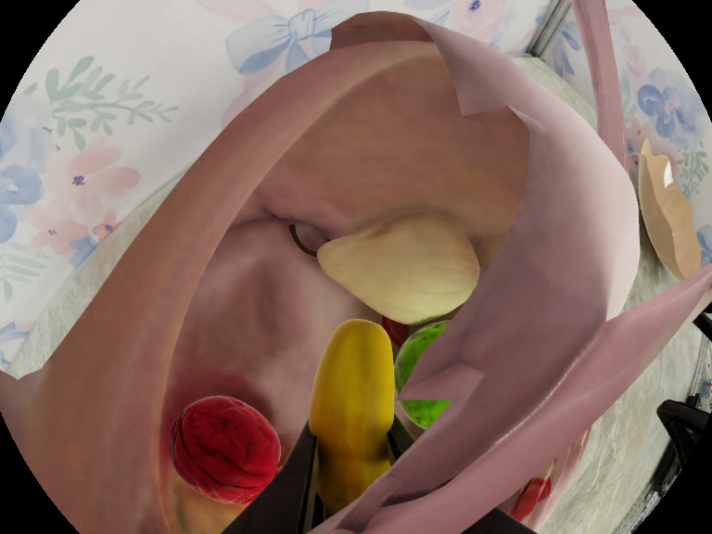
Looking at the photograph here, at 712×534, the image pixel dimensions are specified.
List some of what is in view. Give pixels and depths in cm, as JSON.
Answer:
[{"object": "pale yellow fake pear", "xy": [418, 245], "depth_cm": 12.2}, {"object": "red wrinkled ball", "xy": [208, 438], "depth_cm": 9.2}, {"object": "beige scalloped plate", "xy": [645, 196], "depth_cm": 18.9}]

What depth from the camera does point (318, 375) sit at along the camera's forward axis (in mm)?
80

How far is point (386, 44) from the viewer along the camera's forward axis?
0.57 inches

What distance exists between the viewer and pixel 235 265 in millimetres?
148

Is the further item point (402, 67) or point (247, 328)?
point (247, 328)

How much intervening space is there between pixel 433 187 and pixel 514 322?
108mm

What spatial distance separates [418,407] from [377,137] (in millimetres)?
117

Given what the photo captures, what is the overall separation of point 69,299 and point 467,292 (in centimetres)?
35.4

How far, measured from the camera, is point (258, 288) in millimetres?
159

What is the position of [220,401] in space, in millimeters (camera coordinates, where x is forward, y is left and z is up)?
(116, 72, -72)

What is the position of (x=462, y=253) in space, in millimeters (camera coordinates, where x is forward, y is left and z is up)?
(127, -54, 7)

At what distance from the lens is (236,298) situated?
0.478 ft

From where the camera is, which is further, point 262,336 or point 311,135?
point 262,336

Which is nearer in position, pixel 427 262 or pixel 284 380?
pixel 427 262

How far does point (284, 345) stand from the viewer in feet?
0.525

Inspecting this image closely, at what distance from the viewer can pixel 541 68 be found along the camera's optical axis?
30.3cm

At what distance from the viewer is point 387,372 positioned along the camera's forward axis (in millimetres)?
78

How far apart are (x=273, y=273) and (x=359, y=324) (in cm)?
10.0
